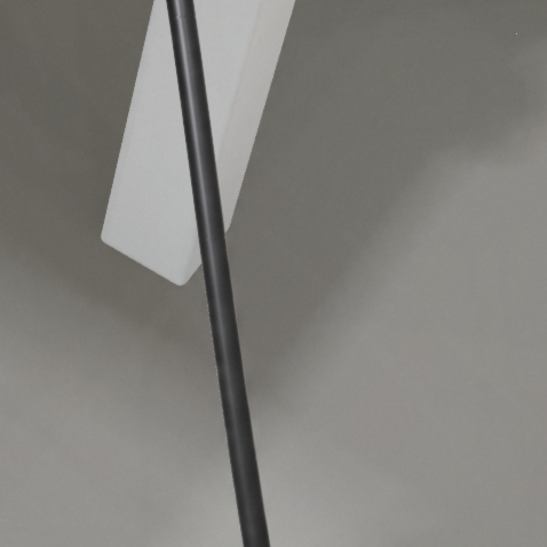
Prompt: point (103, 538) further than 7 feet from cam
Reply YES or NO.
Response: NO

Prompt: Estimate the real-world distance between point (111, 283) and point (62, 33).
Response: A straight line from point (111, 283) to point (62, 33) would be 0.5 feet long.

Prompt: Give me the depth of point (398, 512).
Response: From the lens, point (398, 512) is about 3.9 feet away.

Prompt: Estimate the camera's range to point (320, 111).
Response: From the lens, point (320, 111) is about 4.4 feet away.

